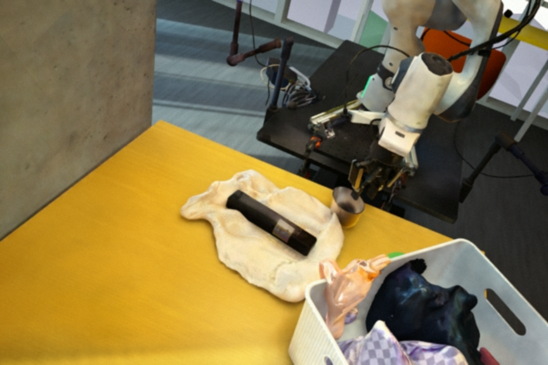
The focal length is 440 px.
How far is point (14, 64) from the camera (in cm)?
65.3
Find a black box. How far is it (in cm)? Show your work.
Location: (259, 215)
Endpoints: (229, 195), (313, 248)
Size in the image = sqrt((313 - 229)**2 + (248 - 195)**2) = 99 px
Physical size ~ 21.1 cm
Depth = focal length * physical size / size in the image = 440 * 21.1 / 99 = 93.8 cm
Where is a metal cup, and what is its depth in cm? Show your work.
Location: (342, 203)
Endpoints: (331, 199), (359, 216)
Size in the image = sqrt((359 - 331)**2 + (216 - 199)**2) = 33 px
Physical size ~ 7.6 cm
Depth = focal length * physical size / size in the image = 440 * 7.6 / 33 = 101.3 cm
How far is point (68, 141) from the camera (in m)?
0.841
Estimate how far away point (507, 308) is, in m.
2.007
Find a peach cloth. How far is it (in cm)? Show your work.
Location: (351, 286)
Endpoints: (319, 269), (363, 299)
Size in the image = sqrt((363 - 319)**2 + (299 - 269)**2) = 53 px
Physical size ~ 8.5 cm
Depth = focal length * physical size / size in the image = 440 * 8.5 / 53 = 70.6 cm
